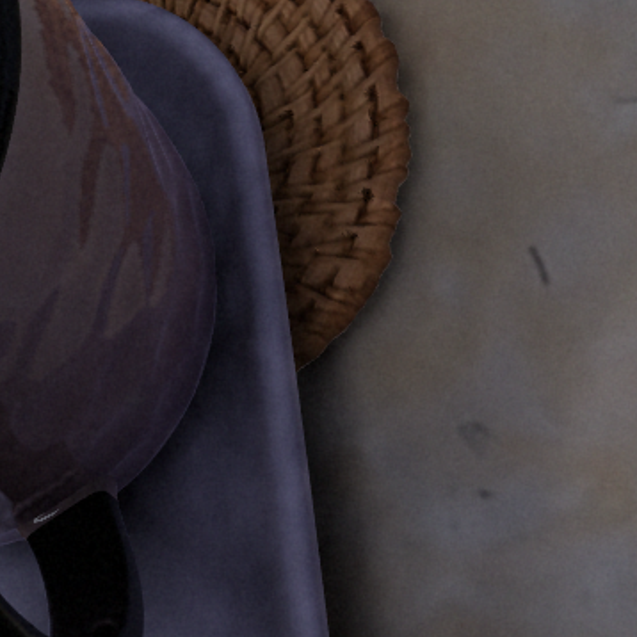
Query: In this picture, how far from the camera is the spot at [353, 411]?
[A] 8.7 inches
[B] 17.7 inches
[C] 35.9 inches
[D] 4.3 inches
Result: A
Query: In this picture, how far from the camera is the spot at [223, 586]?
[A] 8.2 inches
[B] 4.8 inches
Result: A
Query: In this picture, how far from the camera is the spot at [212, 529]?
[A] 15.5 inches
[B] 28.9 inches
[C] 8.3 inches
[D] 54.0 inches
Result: C
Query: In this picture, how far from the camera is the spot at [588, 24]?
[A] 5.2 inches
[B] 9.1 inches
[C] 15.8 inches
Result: B
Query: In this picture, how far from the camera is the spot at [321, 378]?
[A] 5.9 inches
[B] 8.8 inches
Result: B
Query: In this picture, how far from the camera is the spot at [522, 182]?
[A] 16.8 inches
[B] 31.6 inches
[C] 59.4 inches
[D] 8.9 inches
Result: D
